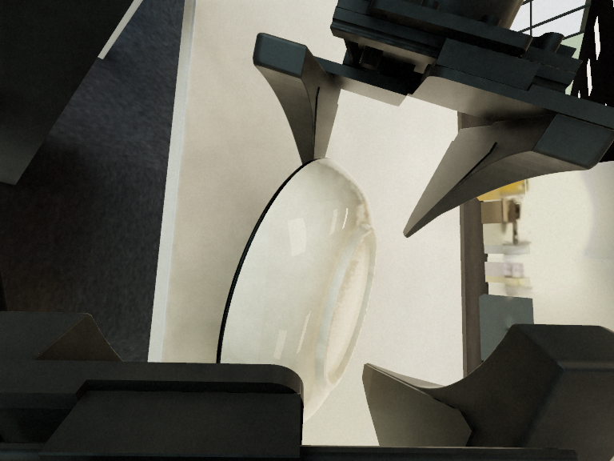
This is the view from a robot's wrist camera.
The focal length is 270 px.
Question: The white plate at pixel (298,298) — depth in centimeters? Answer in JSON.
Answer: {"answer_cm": 11.7}

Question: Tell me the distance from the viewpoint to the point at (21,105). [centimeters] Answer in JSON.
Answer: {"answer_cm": 28.4}

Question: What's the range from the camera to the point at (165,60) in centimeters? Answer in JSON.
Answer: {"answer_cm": 89.6}

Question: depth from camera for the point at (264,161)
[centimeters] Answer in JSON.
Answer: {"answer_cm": 20.9}

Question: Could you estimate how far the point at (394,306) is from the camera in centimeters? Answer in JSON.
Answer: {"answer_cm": 39.1}

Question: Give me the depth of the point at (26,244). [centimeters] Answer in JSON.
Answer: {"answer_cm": 63.3}

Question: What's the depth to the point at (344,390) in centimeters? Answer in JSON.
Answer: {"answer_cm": 28.2}

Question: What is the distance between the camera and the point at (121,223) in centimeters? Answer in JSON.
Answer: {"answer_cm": 78.1}

